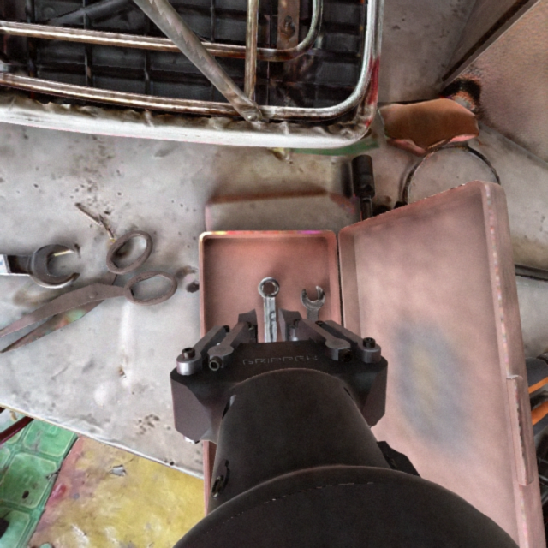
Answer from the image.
Along the approach axis only, how far from the fingertips to the brown scrap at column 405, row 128? The forward distance from the fingertips along the gripper's pointing direction to the brown scrap is 4.3 centimetres.
How far forward of the tool tip is point column 524, row 49, along the tool axis? Point column 524, row 49 lies ahead of the gripper tips, along the gripper axis, by 0.6 centimetres.
By how much, and which way, is the brown scrap off to the side of the gripper? Measured sideways from the fingers, the position of the brown scrap is 13.4 centimetres right.
Estimate depth: point column 234, row 10. In this image, the depth of point column 234, row 10 is roughly 19.9 centimetres.
am I lined up on point column 223, row 303 to within 2 centimetres
Return a boolean. false
